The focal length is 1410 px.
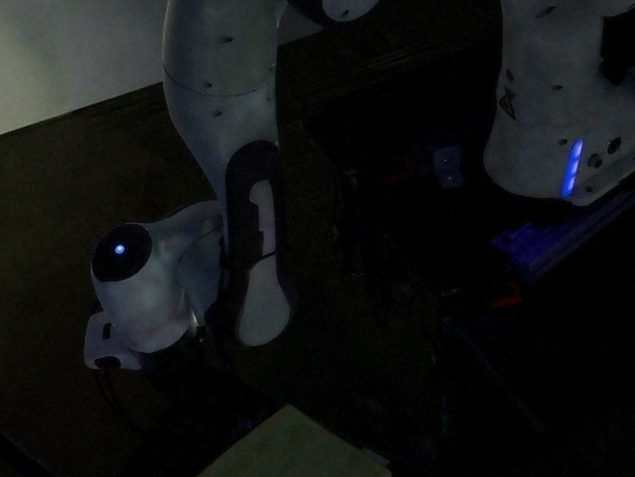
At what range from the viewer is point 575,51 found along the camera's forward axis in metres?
1.55

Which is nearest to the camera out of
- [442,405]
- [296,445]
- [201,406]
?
[201,406]

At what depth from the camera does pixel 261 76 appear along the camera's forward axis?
4.404 feet

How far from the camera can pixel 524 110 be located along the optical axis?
5.314ft

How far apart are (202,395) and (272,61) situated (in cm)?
46.6

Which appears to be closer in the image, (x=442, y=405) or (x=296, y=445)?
(x=442, y=405)

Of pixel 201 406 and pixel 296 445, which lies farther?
pixel 296 445

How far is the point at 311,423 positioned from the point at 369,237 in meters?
0.27

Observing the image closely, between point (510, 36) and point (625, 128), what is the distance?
0.21 metres

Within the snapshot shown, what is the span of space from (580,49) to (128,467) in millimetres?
821

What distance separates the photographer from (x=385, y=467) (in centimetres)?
188.0

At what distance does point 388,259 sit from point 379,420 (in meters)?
0.57

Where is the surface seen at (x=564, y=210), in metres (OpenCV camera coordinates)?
(0.293, -0.033, 1.680)

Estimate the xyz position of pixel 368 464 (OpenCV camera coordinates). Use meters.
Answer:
(0.067, 0.298, 1.855)

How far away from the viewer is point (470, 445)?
80.13 inches

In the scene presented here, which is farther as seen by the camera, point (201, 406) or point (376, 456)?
point (376, 456)

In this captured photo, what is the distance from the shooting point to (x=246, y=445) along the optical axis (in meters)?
1.89

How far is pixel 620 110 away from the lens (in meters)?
1.67

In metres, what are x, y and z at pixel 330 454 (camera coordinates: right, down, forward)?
(0.017, 0.288, 1.876)

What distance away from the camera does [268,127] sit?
4.514ft

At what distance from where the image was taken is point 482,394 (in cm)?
196.4

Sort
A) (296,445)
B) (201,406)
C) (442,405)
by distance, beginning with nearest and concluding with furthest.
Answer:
(201,406)
(442,405)
(296,445)
